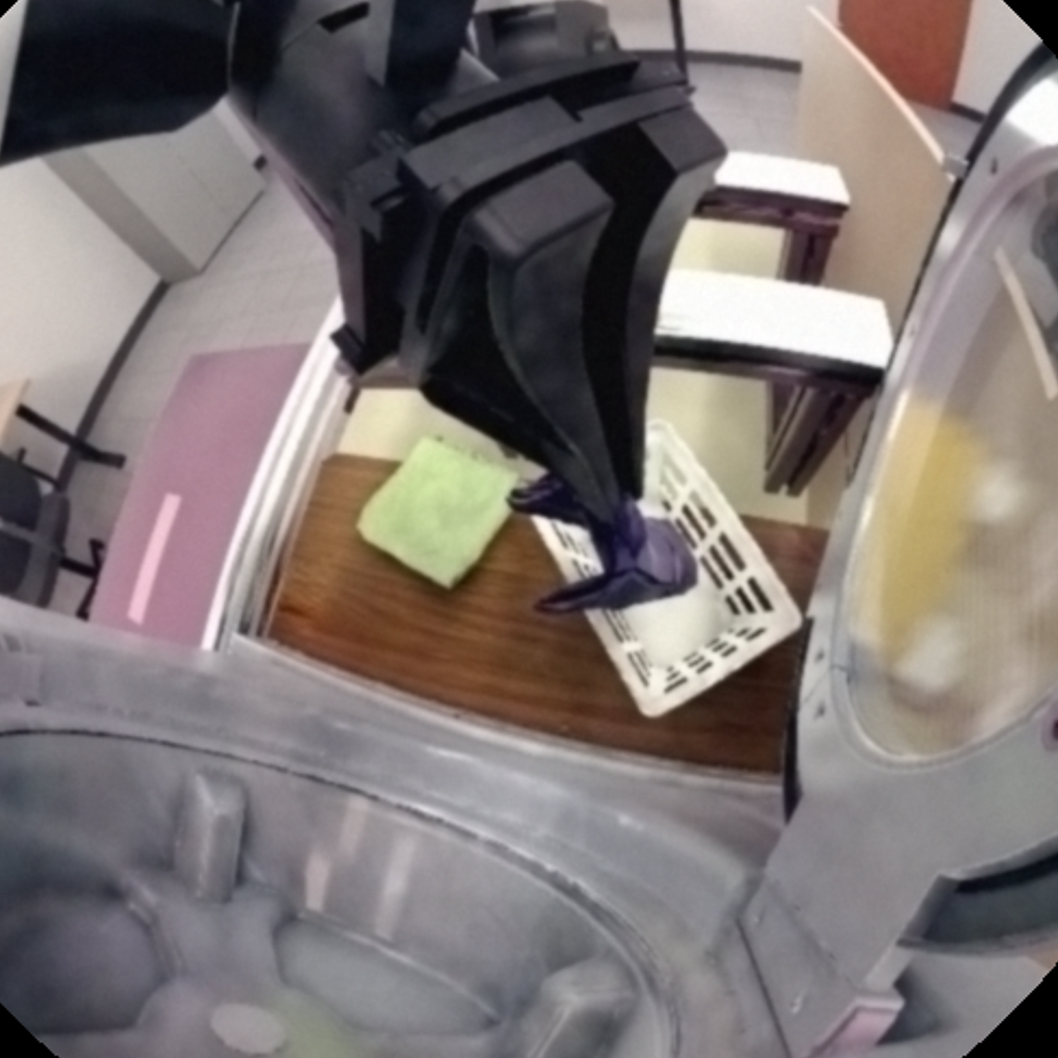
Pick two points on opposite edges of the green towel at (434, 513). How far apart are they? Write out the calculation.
Actual span: about 10.1 cm
Edge pixels: (404, 563), (472, 452)
Apparent span = sqrt((472 - 404)^2 + (563 - 452)^2) = 130 px
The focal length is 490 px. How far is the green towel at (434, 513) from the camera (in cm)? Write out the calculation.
Depth = focal length * actual span / apparent span = 490 * 10.1 / 130 = 38.1 cm
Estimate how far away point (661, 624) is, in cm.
30.1
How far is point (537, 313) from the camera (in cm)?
7.9
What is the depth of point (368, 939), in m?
0.176
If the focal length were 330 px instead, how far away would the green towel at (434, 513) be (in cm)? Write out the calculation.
Depth = focal length * actual span / apparent span = 330 * 10.1 / 130 = 25.6 cm
